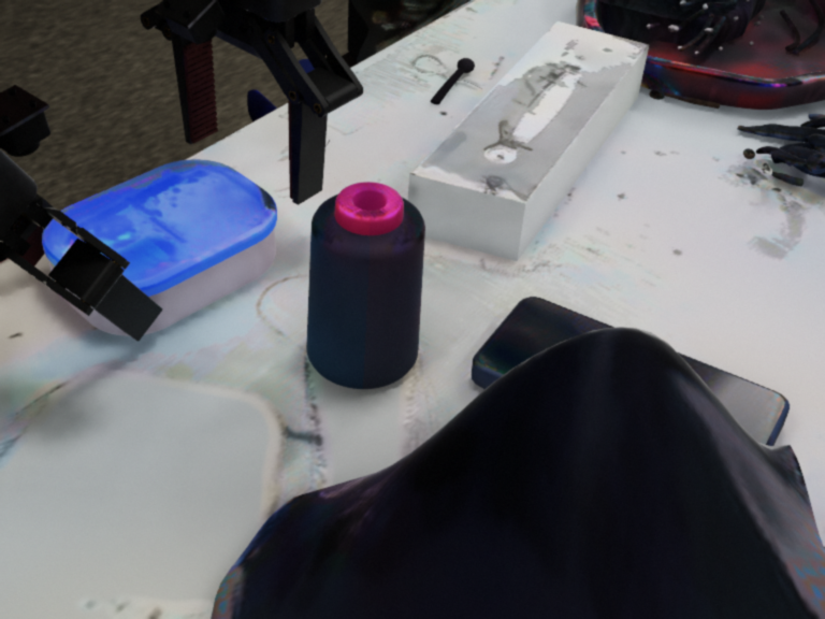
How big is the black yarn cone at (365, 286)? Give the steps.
Real span: about 11.6 cm
Edge pixels: (361, 388), (370, 181)
Span in pixels = sqrt((370 - 361)^2 + (388 - 181)^2) = 207 px
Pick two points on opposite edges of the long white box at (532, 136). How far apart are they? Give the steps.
Real span: about 8.9 cm
Edge pixels: (481, 99), (582, 173)
Span in pixels = sqrt((582 - 481)^2 + (173 - 99)^2) = 125 px
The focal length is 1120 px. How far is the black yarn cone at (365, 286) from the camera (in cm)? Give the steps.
Distance = focal length * real span / span in pixels = 1120 * 11.6 / 207 = 62.8 cm
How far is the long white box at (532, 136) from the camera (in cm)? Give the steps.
Distance = focal length * real span / span in pixels = 1120 * 8.9 / 125 = 79.7 cm
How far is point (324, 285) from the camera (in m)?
0.588
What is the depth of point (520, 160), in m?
0.727
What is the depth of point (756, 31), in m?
0.982
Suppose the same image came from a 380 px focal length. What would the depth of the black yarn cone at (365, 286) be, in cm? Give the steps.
Distance = focal length * real span / span in pixels = 380 * 11.6 / 207 = 21.3 cm
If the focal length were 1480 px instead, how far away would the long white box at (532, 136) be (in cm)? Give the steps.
Distance = focal length * real span / span in pixels = 1480 * 8.9 / 125 = 105.4 cm
